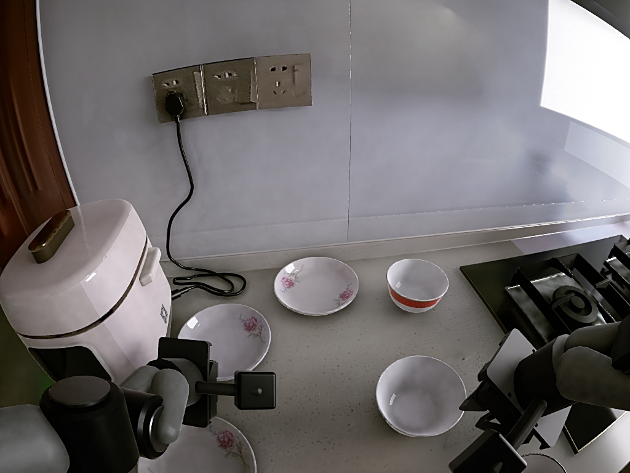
Is the gap between the camera and the surface at 534,331 smaller than 32 centimetres?
a) Yes b) No
=> b) No
Is the gap between the camera and the surface at 352,281 smaller than 30 centimetres?
a) Yes b) No
=> b) No
Is the gap between the camera and the white flower plate at 316,297 smaller than 26 centimetres?
a) No b) Yes
=> a) No
Is the gap between the camera and the black kitchen equipment at 544,308 smaller than 74 centimetres?
a) No b) Yes
=> b) Yes
Is the gap between the camera and the black power cord at 171,101 smaller than 30 centimetres?
a) No b) Yes
=> a) No
Is the gap between the camera and the white bowl at 429,402 smaller than 63 centimetres?
a) Yes b) No
=> a) Yes
What's the camera depth reading for the surface at 413,297?
a) 52.2 centimetres b) 25.6 centimetres
=> a) 52.2 centimetres
